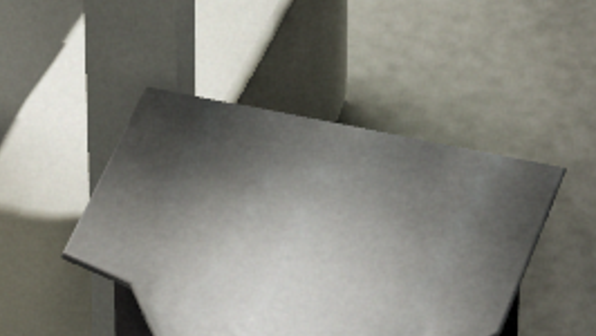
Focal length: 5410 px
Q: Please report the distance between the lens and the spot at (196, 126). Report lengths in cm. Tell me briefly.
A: 445 cm.
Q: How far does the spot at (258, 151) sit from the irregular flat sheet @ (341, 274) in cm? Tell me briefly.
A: Looks like 17 cm.
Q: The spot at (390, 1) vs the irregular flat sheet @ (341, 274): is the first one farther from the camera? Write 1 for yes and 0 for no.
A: 1
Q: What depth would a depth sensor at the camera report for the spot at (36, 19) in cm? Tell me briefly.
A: Roughly 516 cm from the viewpoint.
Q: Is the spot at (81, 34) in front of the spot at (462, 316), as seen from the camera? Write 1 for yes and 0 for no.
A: 0
